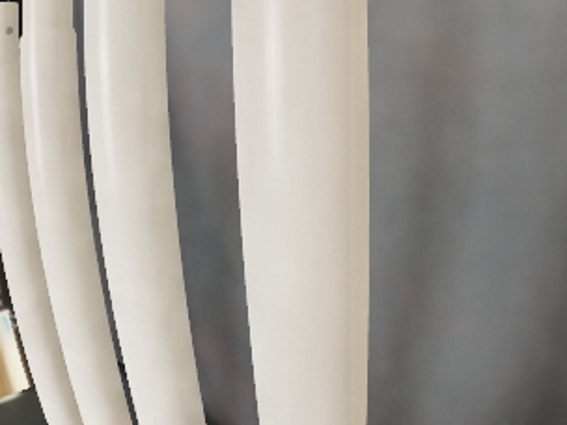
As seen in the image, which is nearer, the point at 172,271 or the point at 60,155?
the point at 172,271

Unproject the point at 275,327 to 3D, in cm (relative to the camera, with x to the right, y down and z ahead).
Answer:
(-0.2, 2.3, 9.5)

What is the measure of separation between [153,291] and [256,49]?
96 mm

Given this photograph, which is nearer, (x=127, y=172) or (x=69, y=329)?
(x=127, y=172)

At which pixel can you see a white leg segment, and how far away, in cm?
(290, 155), 8.7 cm

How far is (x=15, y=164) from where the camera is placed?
0.843ft

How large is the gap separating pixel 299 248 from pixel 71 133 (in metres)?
0.156

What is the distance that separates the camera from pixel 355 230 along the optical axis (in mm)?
93

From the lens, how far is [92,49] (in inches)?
5.51

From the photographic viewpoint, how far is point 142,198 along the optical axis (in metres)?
0.149

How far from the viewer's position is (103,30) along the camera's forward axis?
13.7 centimetres

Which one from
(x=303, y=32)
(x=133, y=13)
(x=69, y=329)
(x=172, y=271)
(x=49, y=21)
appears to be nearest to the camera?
(x=303, y=32)

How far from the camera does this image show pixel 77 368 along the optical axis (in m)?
0.217

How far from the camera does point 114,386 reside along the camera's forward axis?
0.228 meters

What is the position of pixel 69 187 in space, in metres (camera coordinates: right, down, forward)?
(-0.095, -0.014, 0.204)

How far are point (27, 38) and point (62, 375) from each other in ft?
0.686

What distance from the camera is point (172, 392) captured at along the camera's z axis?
0.162 meters

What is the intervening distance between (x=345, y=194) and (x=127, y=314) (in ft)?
0.322
